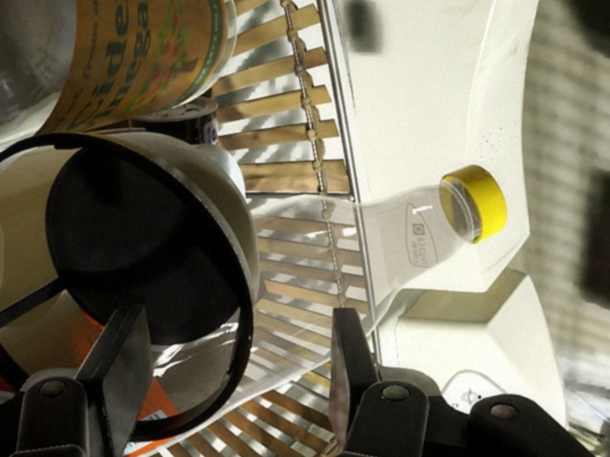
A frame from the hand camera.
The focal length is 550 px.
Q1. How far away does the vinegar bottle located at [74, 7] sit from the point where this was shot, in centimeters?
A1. 11.1 cm

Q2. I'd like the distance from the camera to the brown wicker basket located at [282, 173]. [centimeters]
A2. 26.0 cm

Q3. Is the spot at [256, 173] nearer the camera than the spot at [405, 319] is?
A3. yes

